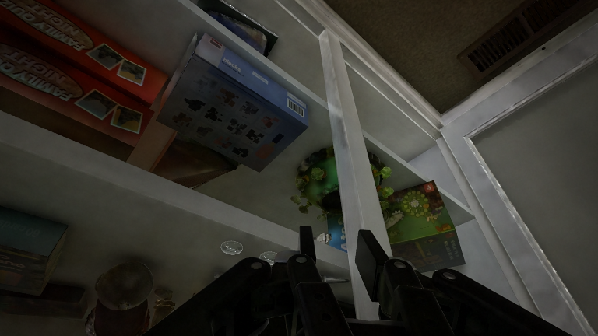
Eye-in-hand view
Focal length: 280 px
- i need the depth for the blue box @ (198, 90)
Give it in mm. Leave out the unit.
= 387
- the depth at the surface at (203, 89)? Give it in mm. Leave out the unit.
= 386
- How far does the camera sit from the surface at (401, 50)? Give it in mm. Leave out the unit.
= 819
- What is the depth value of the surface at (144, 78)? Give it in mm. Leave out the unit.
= 401
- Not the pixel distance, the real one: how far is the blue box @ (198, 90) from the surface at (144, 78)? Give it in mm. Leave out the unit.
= 85
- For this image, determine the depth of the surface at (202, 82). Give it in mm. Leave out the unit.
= 378
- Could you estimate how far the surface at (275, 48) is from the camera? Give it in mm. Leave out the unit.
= 700
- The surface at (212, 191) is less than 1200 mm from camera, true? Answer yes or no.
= yes
